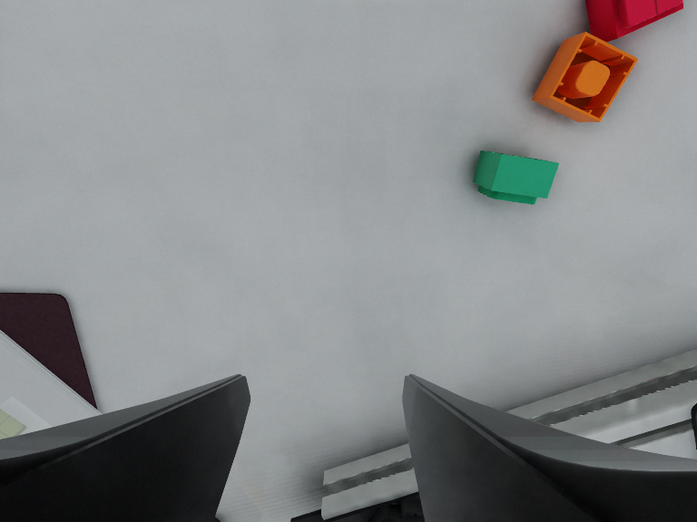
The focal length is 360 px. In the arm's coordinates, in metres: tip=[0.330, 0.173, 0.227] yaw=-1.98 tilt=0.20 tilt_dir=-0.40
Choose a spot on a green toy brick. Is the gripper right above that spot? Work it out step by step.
Green toy brick: at (512, 179)
Going straight down, the gripper lands at: (338, 244)
Offset right in the picture ≈ 0.095 m
Offset up in the picture ≈ 0.048 m
Picture right, in the arm's axes = (cos(yaw), sin(yaw)) = (cos(-1.98), sin(-1.98)) = (-0.398, -0.917)
Picture up, in the arm's axes = (-sin(yaw), cos(yaw)) = (0.917, -0.398)
Move = offset right · picture right + offset up · picture up = 0.095 · (-0.398, -0.917) + 0.048 · (0.917, -0.398) = (0.006, -0.106) m
Target = tip + move = (0.330, 0.173) + (0.006, -0.106) = (0.336, 0.067) m
Distance to move = √(0.006² + (-0.106)²) = 0.106 m
Lined up (within 0.02 m)? 0.106 ≥ 0.02, so no
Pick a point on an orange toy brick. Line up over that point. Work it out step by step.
Orange toy brick: at (575, 71)
Going straight down, the gripper lands at: (338, 244)
Offset right in the picture ≈ 0.125 m
Offset up in the picture ≈ 0.101 m
Picture right, in the arm's axes = (cos(yaw), sin(yaw)) = (cos(-1.98), sin(-1.98)) = (-0.398, -0.917)
Picture up, in the arm's axes = (-sin(yaw), cos(yaw)) = (0.917, -0.398)
Move = offset right · picture right + offset up · picture up = 0.125 · (-0.398, -0.917) + 0.101 · (0.917, -0.398) = (0.043, -0.155) m
Target = tip + move = (0.330, 0.173) + (0.043, -0.155) = (0.373, 0.018) m
Distance to move = √(0.043² + (-0.155)²) = 0.161 m
Lined up before the move (within 0.02 m)? 0.161 ≥ 0.02, so no
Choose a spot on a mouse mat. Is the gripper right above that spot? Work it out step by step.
Mouse mat: at (45, 319)
Going straight down, the gripper lands at: (338, 244)
Offset right in the picture ≈ -0.213 m
Offset up in the picture ≈ -0.055 m
Picture right, in the arm's axes = (cos(yaw), sin(yaw)) = (cos(-1.98), sin(-1.98)) = (-0.398, -0.917)
Picture up, in the arm's axes = (-sin(yaw), cos(yaw)) = (0.917, -0.398)
Move = offset right · picture right + offset up · picture up = -0.213 · (-0.398, -0.917) + (-0.055) · (0.917, -0.398) = (0.034, 0.217) m
Target = tip + move = (0.330, 0.173) + (0.034, 0.217) = (0.364, 0.390) m
Distance to move = √(0.034² + 0.217²) = 0.220 m
Lined up (within 0.02 m)? 0.220 ≥ 0.02, so no
